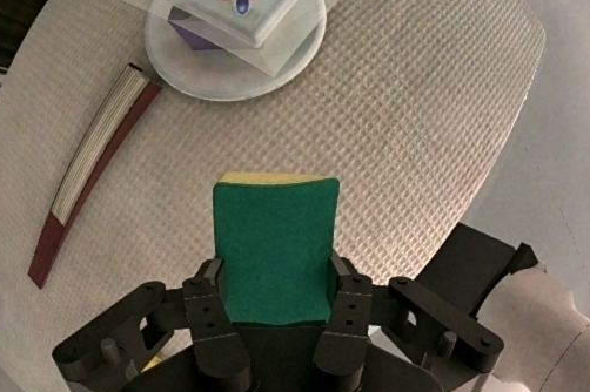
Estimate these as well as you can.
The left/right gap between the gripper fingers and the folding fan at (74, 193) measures 21.1 cm left.
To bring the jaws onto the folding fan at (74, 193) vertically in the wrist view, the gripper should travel 2.8 cm up.
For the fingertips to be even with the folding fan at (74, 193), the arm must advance 9.7 cm.
